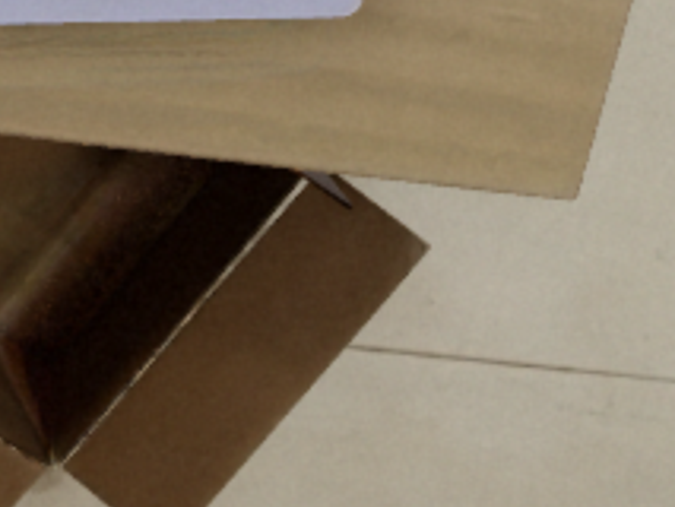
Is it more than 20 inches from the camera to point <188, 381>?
Yep
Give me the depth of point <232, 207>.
36.2 inches
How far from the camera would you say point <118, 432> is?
34.9 inches
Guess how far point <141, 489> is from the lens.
35.5 inches
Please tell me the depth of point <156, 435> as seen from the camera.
35.0 inches
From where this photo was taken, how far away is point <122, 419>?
34.8 inches
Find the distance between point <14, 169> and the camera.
37.8 inches
